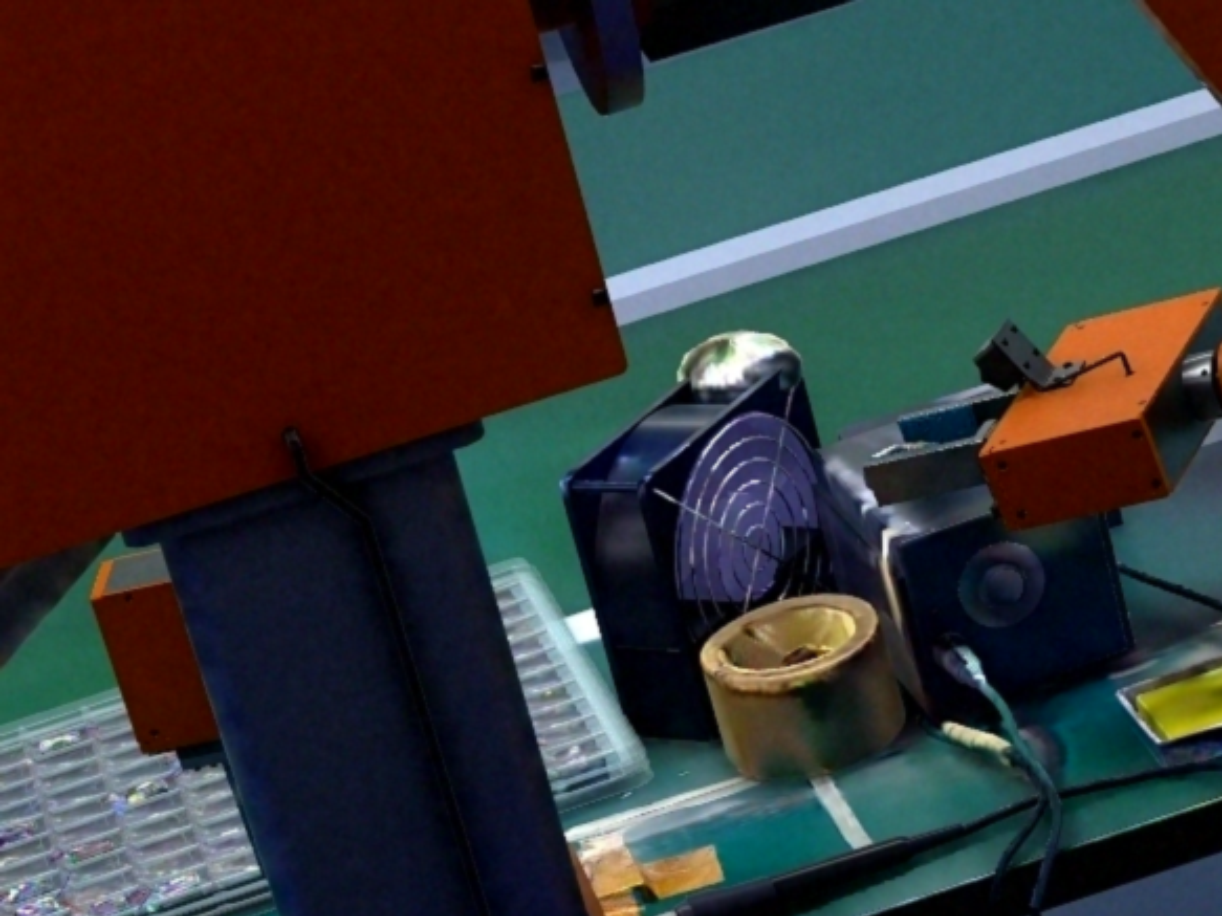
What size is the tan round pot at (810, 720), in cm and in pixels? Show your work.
Physical size ≈ 9.4 cm
Opposite edges: (715, 711), (892, 662)
Size in pixels = √((892 - 715)² + (711 - 662)²) = 184 px
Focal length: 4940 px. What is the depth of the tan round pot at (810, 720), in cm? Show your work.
Distance = focal length × physical size / size in pixels = 4940 × 9.4 / 184 = 252.4 cm
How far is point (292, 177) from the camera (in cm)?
188.6
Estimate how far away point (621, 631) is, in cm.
256.6
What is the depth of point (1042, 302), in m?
3.070
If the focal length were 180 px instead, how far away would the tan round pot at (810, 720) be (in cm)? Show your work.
Distance = focal length × physical size / size in pixels = 180 × 9.4 / 184 = 9.2 cm
